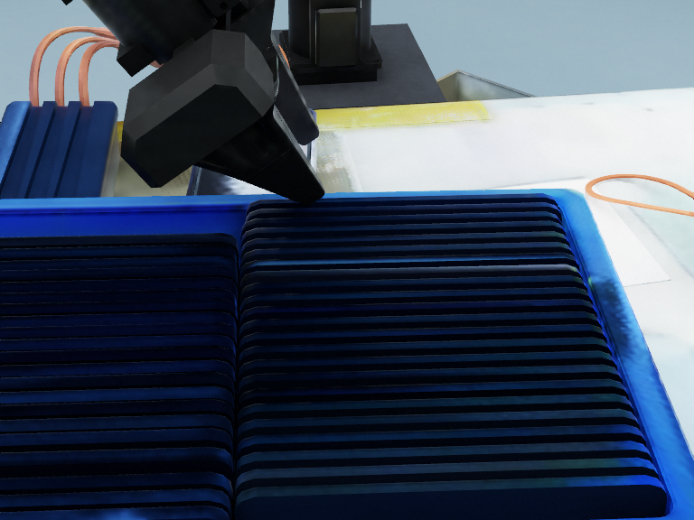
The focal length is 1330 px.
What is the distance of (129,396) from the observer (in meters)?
0.48

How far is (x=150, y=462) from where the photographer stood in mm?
450

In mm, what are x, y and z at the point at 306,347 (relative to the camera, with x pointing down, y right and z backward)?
(34, -16, -515)

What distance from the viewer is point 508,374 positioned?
501 millimetres

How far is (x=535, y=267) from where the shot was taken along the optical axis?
56.6 cm

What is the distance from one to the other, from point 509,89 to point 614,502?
4.000ft

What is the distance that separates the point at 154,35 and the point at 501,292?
18.1cm

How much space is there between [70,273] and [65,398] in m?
0.09

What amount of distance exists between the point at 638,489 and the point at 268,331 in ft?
0.52

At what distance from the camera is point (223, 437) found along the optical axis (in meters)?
0.46

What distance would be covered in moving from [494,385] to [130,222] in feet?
0.69

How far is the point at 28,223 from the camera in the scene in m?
0.62

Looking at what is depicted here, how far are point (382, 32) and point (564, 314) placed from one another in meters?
0.49

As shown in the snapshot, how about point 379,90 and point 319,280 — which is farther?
point 379,90

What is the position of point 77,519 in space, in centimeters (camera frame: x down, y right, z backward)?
(8.3, -8.6, -42.5)

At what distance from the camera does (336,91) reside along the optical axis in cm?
89.4

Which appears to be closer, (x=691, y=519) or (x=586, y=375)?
(x=691, y=519)

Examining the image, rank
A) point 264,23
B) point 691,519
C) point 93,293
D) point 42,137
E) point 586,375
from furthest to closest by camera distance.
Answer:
point 42,137 → point 264,23 → point 93,293 → point 586,375 → point 691,519

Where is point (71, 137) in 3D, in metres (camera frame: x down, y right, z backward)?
(-0.068, -0.153, -0.739)

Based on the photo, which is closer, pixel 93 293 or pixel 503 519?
pixel 503 519

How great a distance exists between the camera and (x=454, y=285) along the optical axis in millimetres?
555

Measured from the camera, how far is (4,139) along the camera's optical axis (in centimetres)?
73.2

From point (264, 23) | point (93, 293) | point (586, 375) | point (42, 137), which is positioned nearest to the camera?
point (586, 375)
